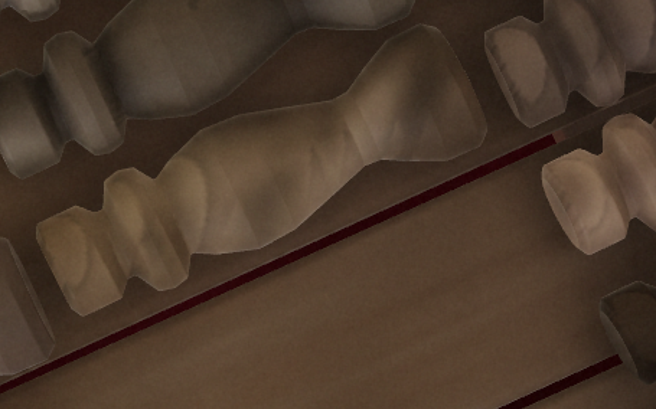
> Along the viewing direction, how far away is the spot at pixel (147, 137), in cm? A rough figure will do.
roughly 56 centimeters
> What's the z-distance of the spot at pixel (205, 402) from the camera, in cm? A rough figure will do.
roughly 56 centimeters
> For this image, determine the depth of the turned wooden spindle at pixel (649, 177). Give it in cm. A rough figure will do.
roughly 54 centimeters
> How far from the camera would you say the spot at pixel (154, 385) is, in cm? A rough figure will do.
roughly 56 centimeters
